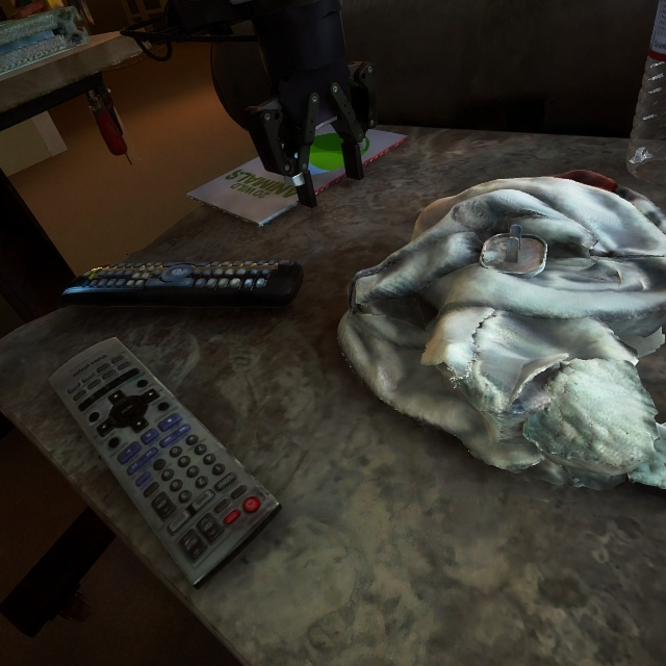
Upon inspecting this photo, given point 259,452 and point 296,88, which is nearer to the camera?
point 259,452

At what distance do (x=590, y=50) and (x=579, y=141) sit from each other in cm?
7.9

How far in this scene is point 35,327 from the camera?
1.364ft

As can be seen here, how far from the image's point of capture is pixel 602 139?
1.535 ft

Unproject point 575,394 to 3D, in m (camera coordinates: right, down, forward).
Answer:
(0.103, 0.026, 0.201)

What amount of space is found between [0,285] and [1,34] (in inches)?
11.38

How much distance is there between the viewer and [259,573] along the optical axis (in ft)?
0.712

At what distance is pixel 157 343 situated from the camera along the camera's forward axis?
363 mm

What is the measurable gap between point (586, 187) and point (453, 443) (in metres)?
0.188

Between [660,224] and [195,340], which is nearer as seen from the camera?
[660,224]

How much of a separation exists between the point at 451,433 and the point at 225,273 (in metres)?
0.207

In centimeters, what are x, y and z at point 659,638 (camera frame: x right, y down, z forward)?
(11.8, 11.0, 17.1)

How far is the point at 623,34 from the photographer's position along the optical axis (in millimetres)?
423

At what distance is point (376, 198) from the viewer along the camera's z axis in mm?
470

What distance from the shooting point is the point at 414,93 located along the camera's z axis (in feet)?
1.864

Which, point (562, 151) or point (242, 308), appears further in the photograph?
point (562, 151)

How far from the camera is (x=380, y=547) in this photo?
0.215m
